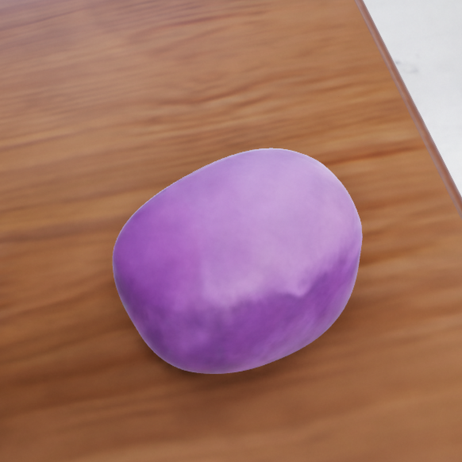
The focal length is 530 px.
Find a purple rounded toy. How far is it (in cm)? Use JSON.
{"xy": [232, 272], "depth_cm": 12.2}
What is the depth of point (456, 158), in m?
1.10
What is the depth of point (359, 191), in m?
0.19
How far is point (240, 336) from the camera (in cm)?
12.7
